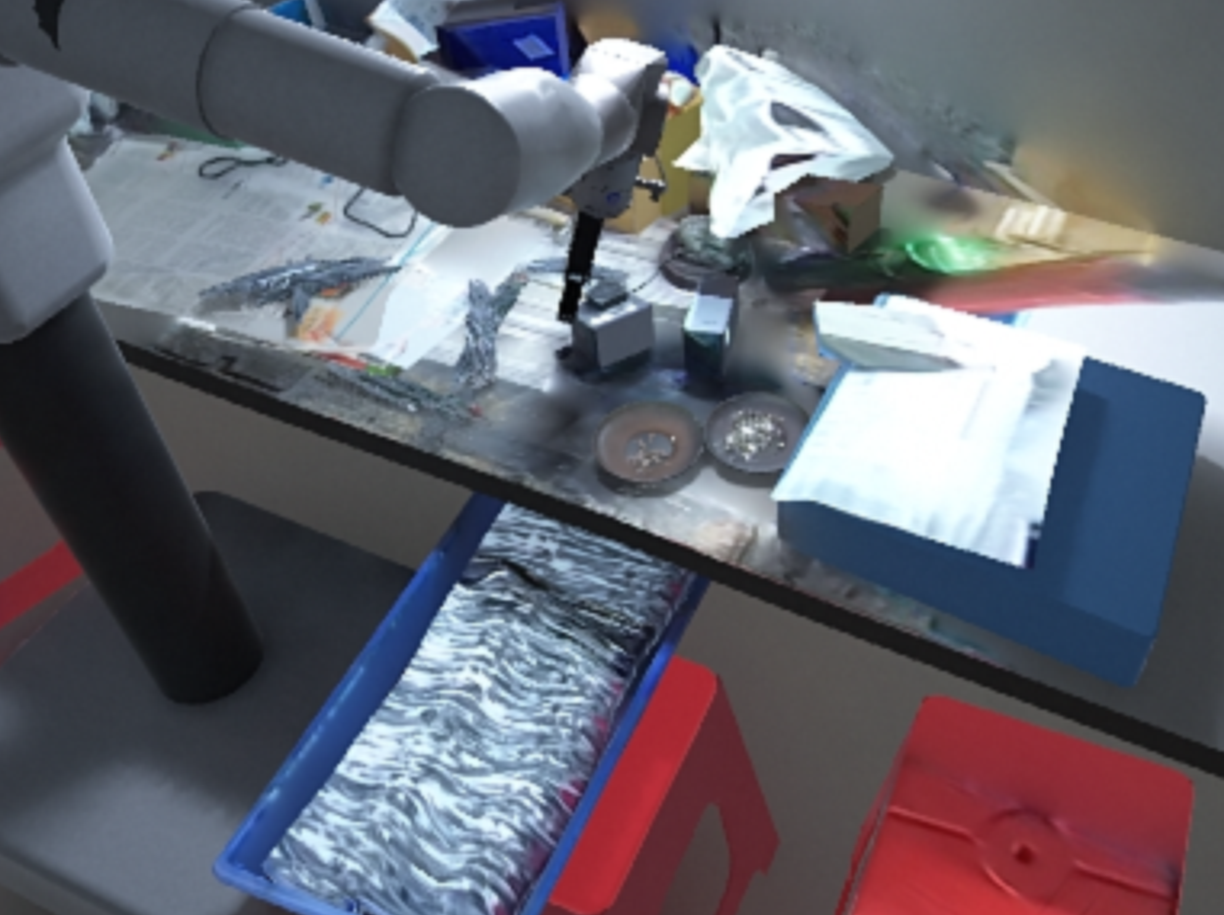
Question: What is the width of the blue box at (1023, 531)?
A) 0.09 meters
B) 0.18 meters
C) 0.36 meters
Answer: C

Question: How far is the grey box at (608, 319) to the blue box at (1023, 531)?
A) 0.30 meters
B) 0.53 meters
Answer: B

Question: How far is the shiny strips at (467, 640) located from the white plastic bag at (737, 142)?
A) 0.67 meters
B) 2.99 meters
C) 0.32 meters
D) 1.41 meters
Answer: A

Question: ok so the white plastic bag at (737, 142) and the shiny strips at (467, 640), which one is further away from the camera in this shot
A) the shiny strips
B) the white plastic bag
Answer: B

